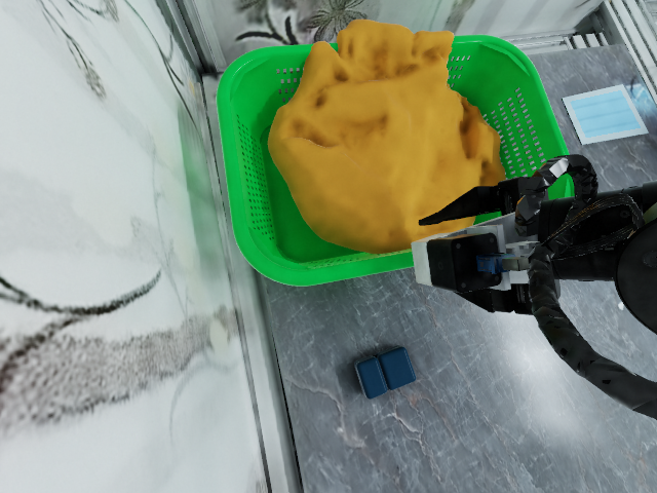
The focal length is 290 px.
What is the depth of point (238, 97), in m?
0.315
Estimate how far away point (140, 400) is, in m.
0.156
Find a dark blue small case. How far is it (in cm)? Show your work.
Location: (399, 373)
Endpoints: (359, 381), (410, 362)
Span in the image = √((410 − 359)² + (381 − 362)²) = 54 px
True span ≈ 6.4 cm
Distance = focal length × true span ÷ span in the image = 290 × 6.4 ÷ 54 = 34.4 cm
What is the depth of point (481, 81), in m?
0.390
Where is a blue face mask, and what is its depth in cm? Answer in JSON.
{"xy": [587, 108], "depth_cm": 47.0}
